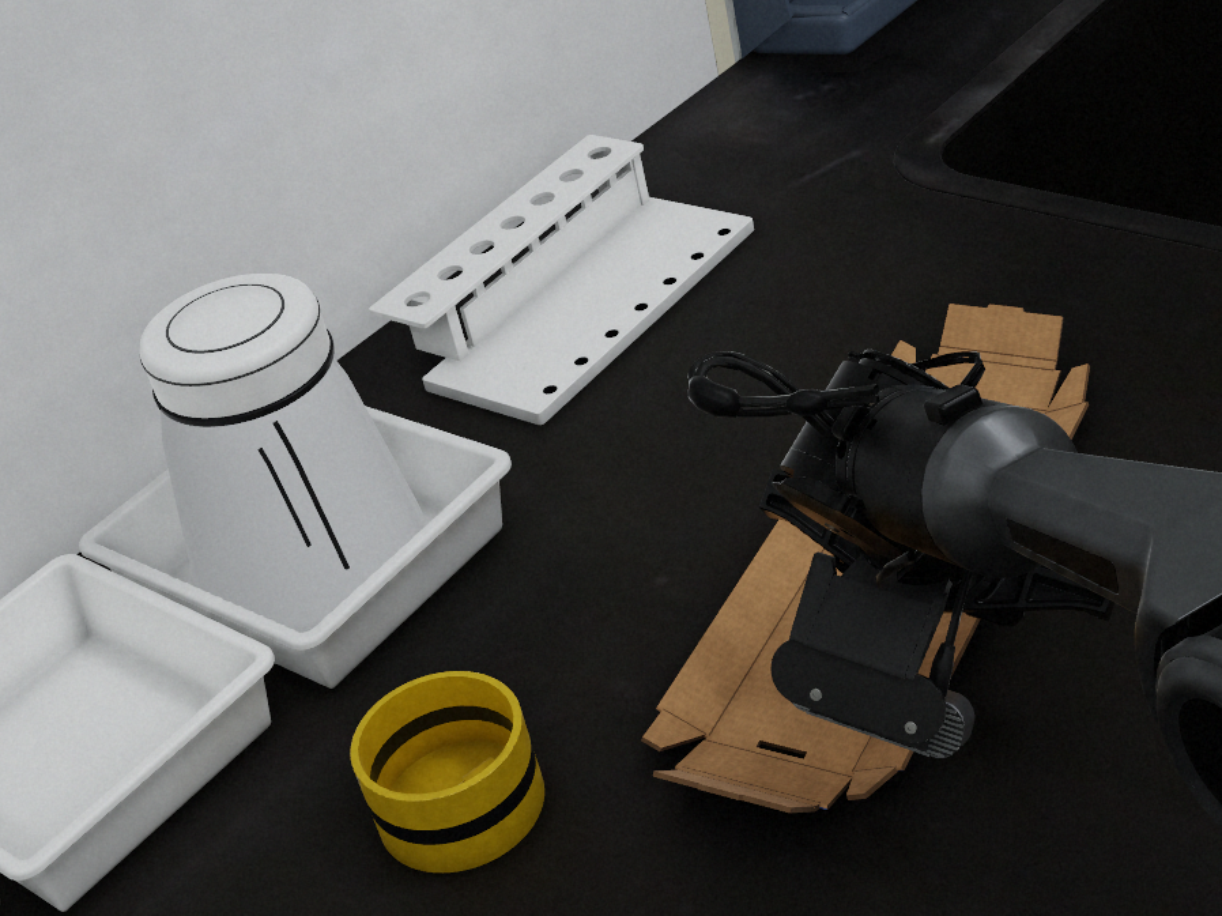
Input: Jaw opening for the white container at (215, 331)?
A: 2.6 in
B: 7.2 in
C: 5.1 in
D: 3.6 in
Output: D: 3.6 in
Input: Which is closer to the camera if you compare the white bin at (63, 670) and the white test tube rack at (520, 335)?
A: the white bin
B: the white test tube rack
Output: A: the white bin
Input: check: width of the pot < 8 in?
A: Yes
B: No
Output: A: Yes
